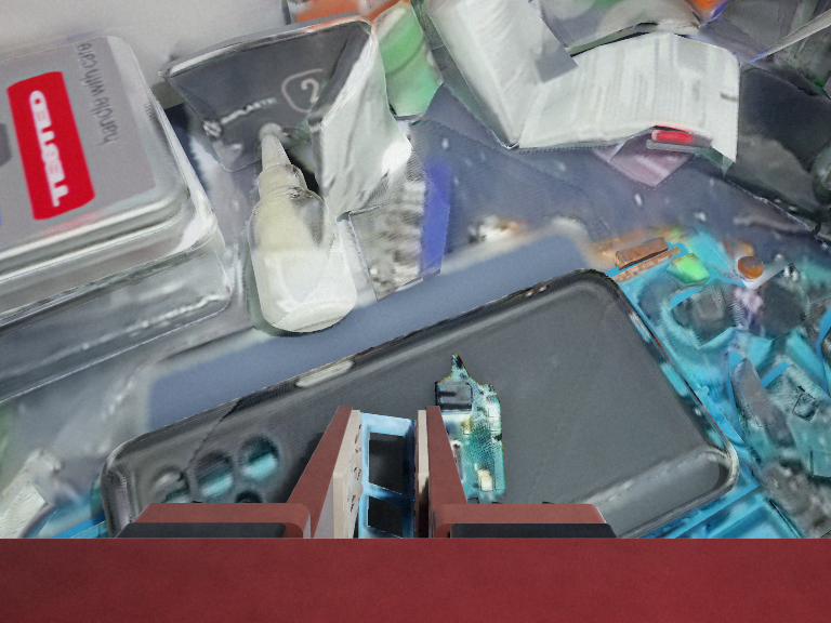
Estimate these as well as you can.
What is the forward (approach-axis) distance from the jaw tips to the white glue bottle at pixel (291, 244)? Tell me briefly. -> Close to 49 millimetres.
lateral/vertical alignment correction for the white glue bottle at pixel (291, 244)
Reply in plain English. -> 33 millimetres to the left and 50 millimetres up in the gripper frame.
